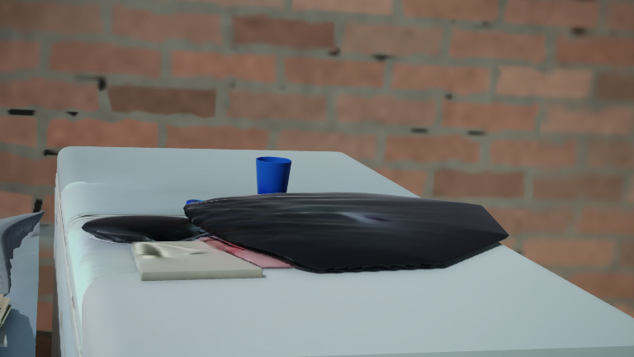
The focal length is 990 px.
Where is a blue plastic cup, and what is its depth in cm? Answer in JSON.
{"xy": [274, 168], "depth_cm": 144.6}
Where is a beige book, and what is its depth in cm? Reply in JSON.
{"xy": [157, 261], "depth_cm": 109.2}
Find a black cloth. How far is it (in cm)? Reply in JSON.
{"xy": [383, 223], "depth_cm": 129.6}
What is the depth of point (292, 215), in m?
1.274
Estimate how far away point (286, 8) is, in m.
2.112
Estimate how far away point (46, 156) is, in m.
2.075
